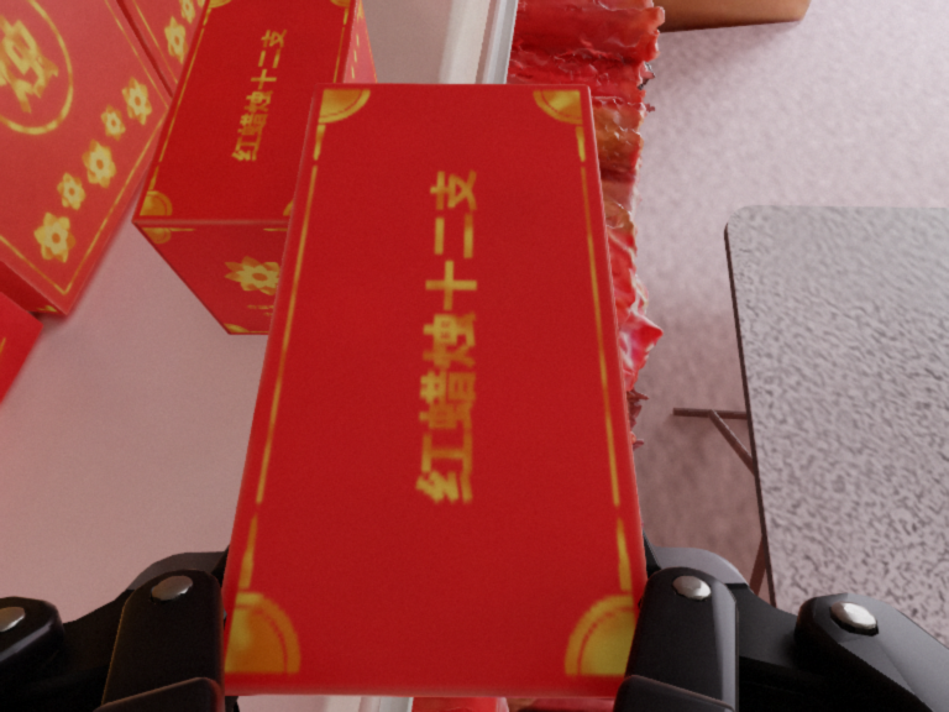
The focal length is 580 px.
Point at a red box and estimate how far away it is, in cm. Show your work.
Pixel: (463, 488)
Opposite edges: (258, 389), (625, 391)
Size in the image = sqrt((625 - 258)^2 + (391 - 389)^2) = 367 px
True size ≈ 6.2 cm
Distance from the camera = focal length * true size / size in the image = 580 * 6.2 / 367 = 9.8 cm
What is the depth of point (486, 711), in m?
0.393
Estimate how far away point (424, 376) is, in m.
0.099
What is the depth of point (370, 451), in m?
0.093
